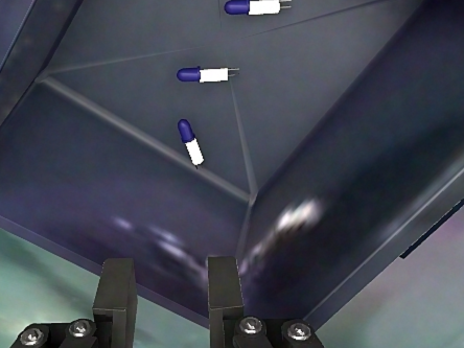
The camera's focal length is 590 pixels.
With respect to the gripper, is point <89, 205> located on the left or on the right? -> left
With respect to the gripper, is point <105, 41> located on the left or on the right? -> left
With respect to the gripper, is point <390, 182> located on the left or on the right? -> right
